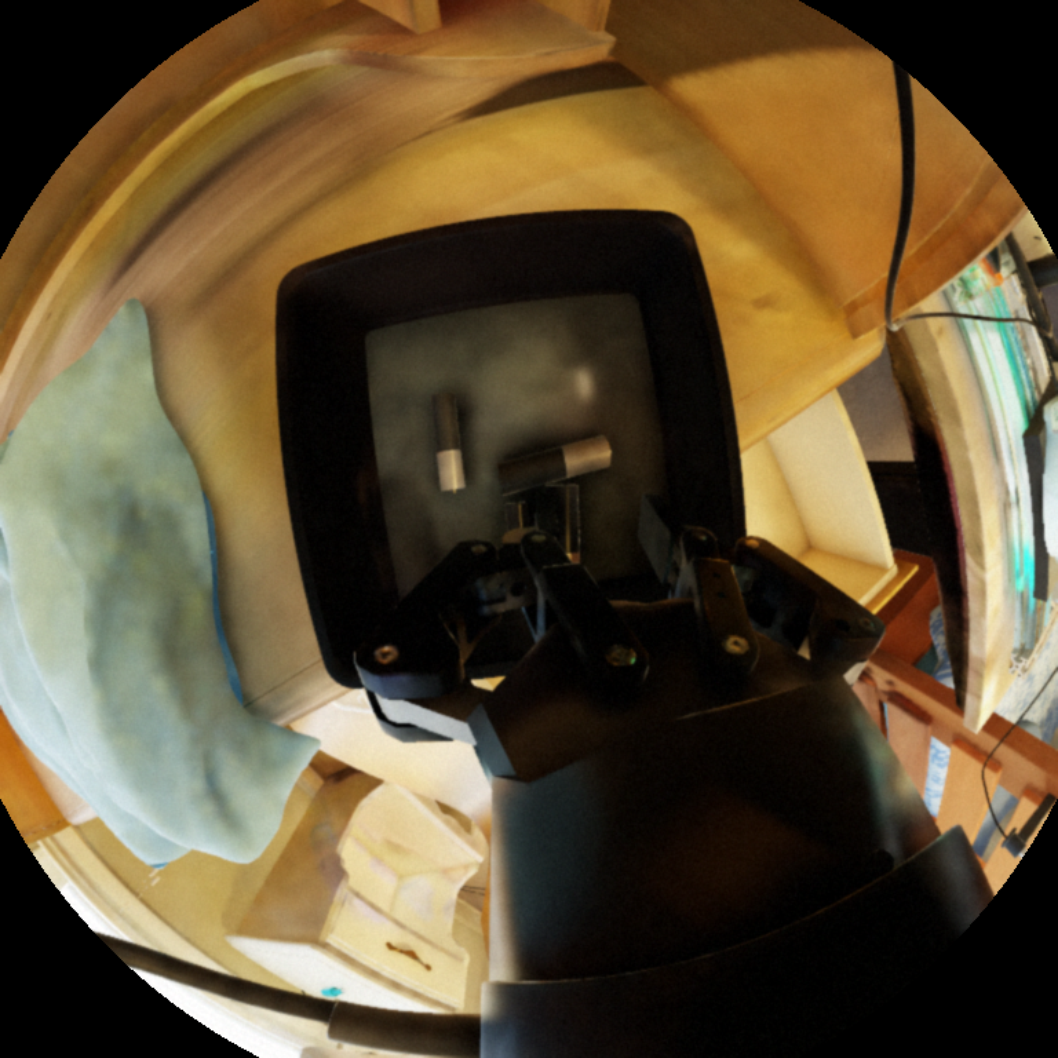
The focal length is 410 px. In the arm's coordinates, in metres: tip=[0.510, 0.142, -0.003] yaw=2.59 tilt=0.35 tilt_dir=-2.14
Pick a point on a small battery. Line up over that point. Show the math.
Small battery: at (452, 477)
Where the gripper would land: (591, 512)
Offset right in the image ≈ -0.062 m
Offset up in the image ≈ 0.016 m
Image right, in the arm's axes = (cos(yaw), sin(yaw)) = (cos(2.59), sin(2.59)) = (-0.852, 0.524)
Image up, in the arm's axes = (-sin(yaw), cos(yaw)) = (-0.524, -0.852)
Move = offset right × image right + offset up × image up = -0.062 × (-0.852, 0.524) + 0.016 × (-0.524, -0.852) = (0.044, -0.046) m
New position = tip + move = (0.510, 0.142) + (0.044, -0.046) = (0.554, 0.096) m
Distance to move = √(0.044² + (-0.046)²) = 0.064 m
Lined up already (within 0.02 m)? 0.064 ≥ 0.02, so no
